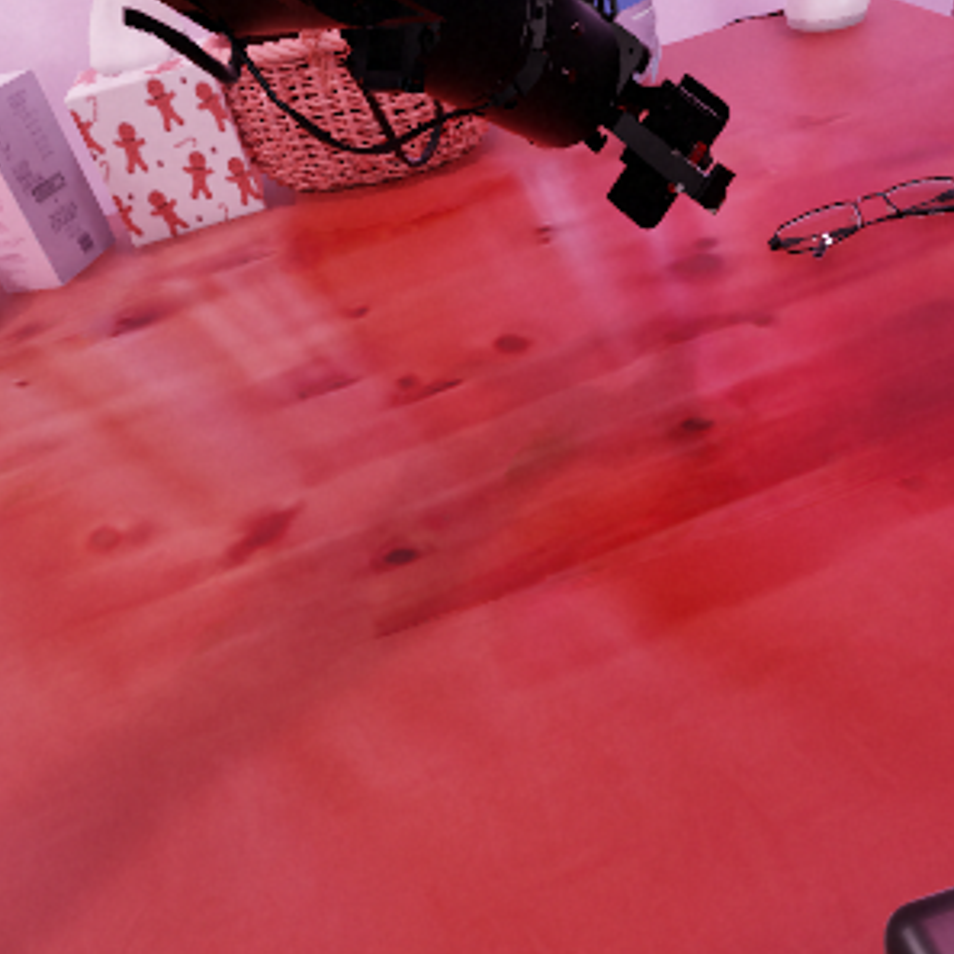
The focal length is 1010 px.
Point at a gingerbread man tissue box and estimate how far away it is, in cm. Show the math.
Pixel: (168, 142)
Opposite edges: (99, 173), (231, 114)
Size in pixels = √((231 - 99)² + (173 - 114)²) = 145 px
True size ≈ 11.6 cm
Distance = focal length · true size / size in pixels = 1010 · 11.6 / 145 = 80.8 cm
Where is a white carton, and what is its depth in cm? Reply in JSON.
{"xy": [40, 175], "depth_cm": 79.7}
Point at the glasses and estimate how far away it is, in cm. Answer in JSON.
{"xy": [830, 223], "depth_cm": 59.7}
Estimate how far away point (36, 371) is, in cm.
69.3
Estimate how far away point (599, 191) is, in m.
0.74
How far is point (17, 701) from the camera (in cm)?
42.3
